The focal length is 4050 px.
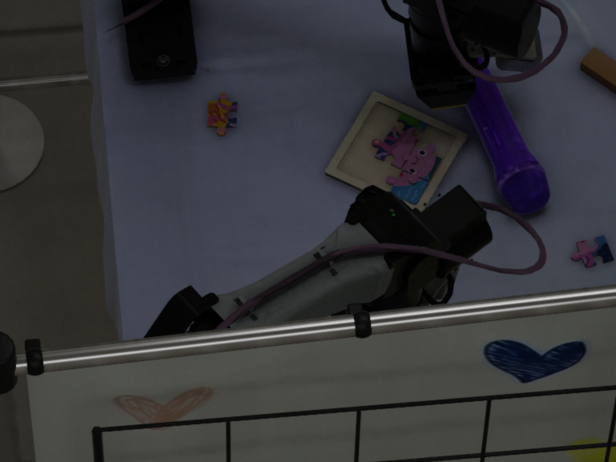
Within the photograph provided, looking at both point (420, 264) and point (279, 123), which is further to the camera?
point (279, 123)

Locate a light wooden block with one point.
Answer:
[607,76]

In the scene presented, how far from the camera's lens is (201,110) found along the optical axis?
4.134 meters

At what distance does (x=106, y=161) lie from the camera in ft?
13.509

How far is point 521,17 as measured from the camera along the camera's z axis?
3872 millimetres

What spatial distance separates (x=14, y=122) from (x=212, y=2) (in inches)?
32.48

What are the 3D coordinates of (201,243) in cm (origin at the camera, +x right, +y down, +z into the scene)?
(-10.7, 1.2, 405.9)

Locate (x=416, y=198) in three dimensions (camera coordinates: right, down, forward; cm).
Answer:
(11.0, -3.3, 408.0)

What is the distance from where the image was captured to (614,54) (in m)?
4.172

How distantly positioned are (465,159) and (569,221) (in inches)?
4.92

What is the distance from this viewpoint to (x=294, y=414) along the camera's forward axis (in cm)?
307.3

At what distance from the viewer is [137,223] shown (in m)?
4.068

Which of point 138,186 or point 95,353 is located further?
point 138,186

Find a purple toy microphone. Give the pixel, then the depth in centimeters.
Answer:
(487, 110), 409.1 centimeters

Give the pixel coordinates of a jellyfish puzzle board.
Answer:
(385,112)

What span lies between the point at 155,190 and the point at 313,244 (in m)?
0.172

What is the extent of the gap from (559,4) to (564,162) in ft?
0.623

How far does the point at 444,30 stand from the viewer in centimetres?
382.6

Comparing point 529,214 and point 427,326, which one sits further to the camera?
point 529,214

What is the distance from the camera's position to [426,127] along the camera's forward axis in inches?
162.33
